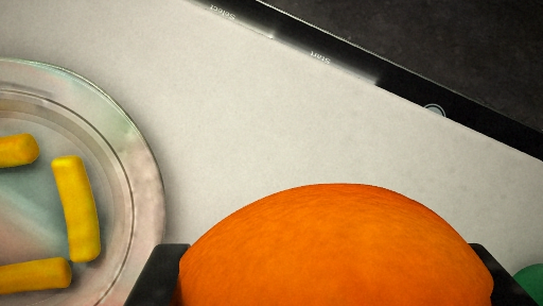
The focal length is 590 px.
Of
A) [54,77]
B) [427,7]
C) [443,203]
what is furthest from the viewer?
[427,7]

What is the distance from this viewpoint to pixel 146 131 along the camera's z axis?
30.4 cm

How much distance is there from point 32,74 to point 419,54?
105.9 cm

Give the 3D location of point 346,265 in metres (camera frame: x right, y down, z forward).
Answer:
(0.011, 0.016, 0.084)

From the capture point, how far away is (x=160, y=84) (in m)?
0.303

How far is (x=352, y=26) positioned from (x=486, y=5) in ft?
0.970

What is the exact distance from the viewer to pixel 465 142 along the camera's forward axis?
332 mm

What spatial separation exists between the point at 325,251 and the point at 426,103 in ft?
1.062

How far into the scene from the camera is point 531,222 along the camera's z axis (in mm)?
343

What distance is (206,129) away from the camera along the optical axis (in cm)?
30.9

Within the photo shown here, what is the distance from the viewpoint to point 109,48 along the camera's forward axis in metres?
0.297

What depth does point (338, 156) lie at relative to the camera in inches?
12.65

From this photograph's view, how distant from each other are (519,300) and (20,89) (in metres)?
0.251

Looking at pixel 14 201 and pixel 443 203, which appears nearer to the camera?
pixel 14 201

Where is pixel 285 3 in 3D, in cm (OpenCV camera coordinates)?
(2.9, -29.9, 117.7)

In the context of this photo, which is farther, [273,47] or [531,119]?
[531,119]

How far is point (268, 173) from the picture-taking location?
31.6cm

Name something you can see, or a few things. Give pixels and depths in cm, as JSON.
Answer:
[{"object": "yellow fry", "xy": [74, 200], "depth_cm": 28.6}]
